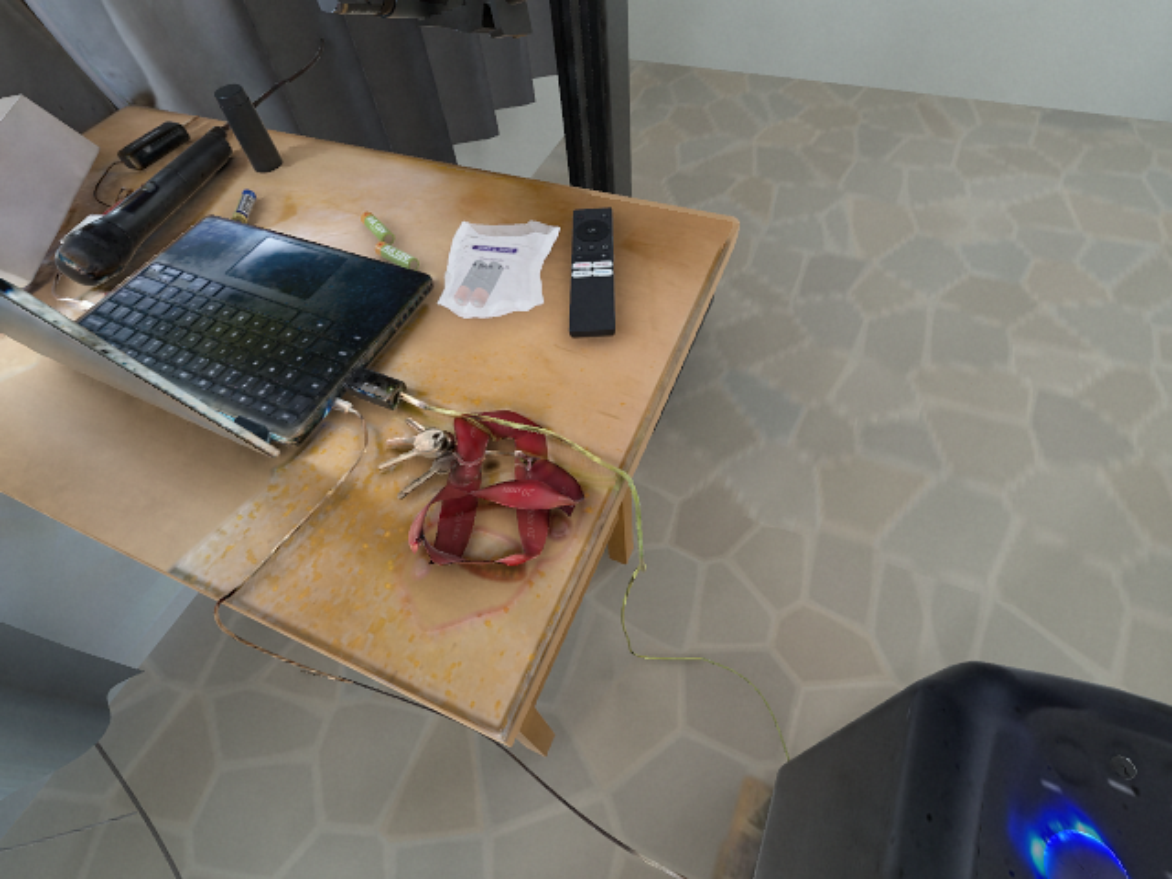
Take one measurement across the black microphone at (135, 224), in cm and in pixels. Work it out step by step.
Physical size ≈ 16.6 cm
Endpoints: (64, 274), (190, 187)
Size in the image = √((190 − 64)² + (274 − 187)²) = 153 px
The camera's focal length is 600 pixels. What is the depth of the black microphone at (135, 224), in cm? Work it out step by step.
Depth = focal length × physical size ÷ size in the image = 600 × 16.6 ÷ 153 = 65.1 cm
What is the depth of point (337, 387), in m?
0.493
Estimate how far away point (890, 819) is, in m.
0.429
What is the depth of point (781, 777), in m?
0.880
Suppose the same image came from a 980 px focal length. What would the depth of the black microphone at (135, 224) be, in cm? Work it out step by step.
Depth = focal length × physical size ÷ size in the image = 980 × 16.6 ÷ 153 = 106.3 cm
